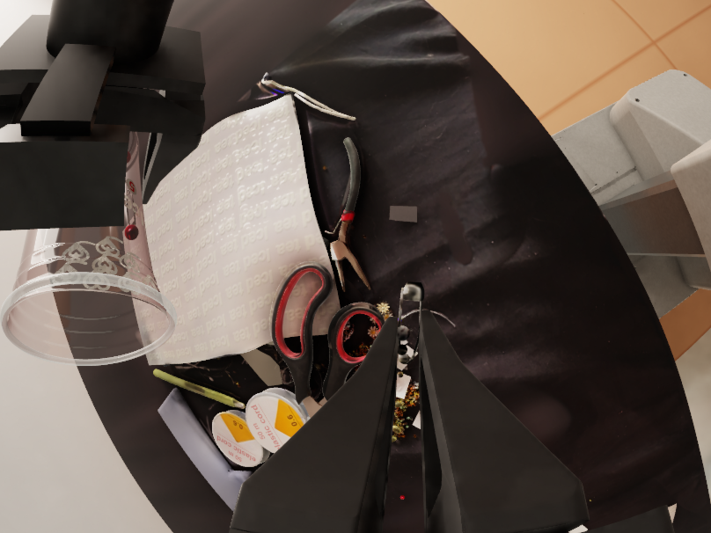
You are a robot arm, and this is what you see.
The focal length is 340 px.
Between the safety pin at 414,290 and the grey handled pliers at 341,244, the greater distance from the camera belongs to the grey handled pliers.
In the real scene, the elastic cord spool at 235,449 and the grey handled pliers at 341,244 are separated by 0.233 m, point to point.
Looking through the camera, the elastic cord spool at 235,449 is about 0.298 m away.
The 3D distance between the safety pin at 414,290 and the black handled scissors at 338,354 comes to 0.165 m.
